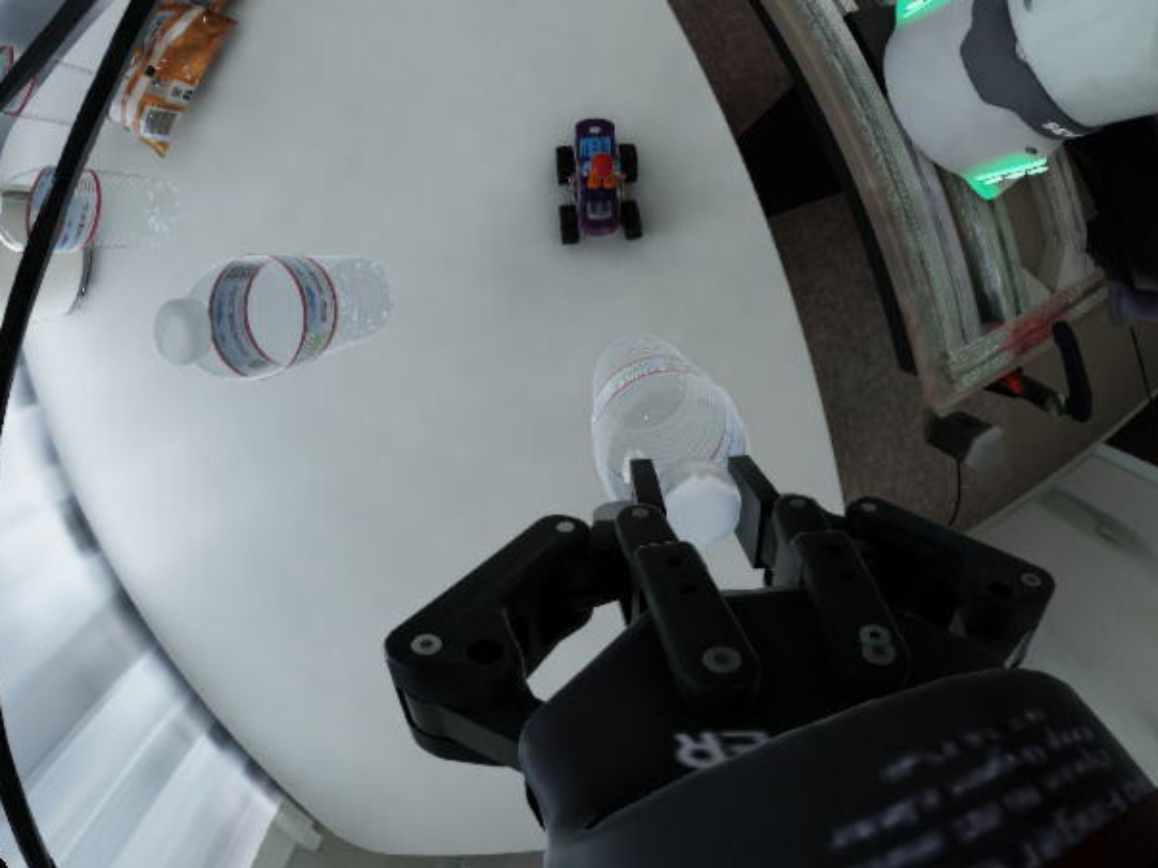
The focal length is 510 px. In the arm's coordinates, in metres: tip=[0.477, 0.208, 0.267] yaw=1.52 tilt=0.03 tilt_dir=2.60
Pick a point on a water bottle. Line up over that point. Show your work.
Water bottle: at (628, 419)
Going straight down, the gripper lands at: (638, 381)
Offset right in the picture ≈ -0.019 m
Offset up in the picture ≈ 0.018 m, after correcting for the viewing angle (in raw pixels, the point is below the landing spot)
Picture right, in the arm's axes = (cos(yaw), sin(yaw)) = (cos(1.52), sin(1.52)) = (0.051, 0.999)
Picture up, in the arm's axes = (-sin(yaw), cos(yaw)) = (-0.999, 0.051)
Move = offset right × picture right + offset up × picture up = -0.019 × (0.051, 0.999) + 0.018 × (-0.999, 0.051) = (-0.019, -0.018) m
New position = tip + move = (0.477, 0.208) + (-0.019, -0.018) = (0.458, 0.190) m
Distance to move = √((-0.019)² + (-0.018)²) = 0.026 m
Lined up already (within 0.02 m)? 0.026 ≥ 0.02, so no
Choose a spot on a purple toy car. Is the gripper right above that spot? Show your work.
Purple toy car: at (605, 216)
Going straight down, the gripper lands at: (638, 381)
Offset right in the picture ≈ -0.019 m
Offset up in the picture ≈ 0.105 m
Picture right, in the arm's axes = (cos(yaw), sin(yaw)) = (cos(1.52), sin(1.52)) = (0.051, 0.999)
Picture up, in the arm's axes = (-sin(yaw), cos(yaw)) = (-0.999, 0.051)
Move = offset right × picture right + offset up × picture up = -0.019 × (0.051, 0.999) + 0.105 × (-0.999, 0.051) = (-0.106, -0.014) m
New position = tip + move = (0.477, 0.208) + (-0.106, -0.014) = (0.371, 0.194) m
Distance to move = √((-0.106)² + (-0.014)²) = 0.107 m
Lined up (within 0.02 m)? 0.107 ≥ 0.02, so no
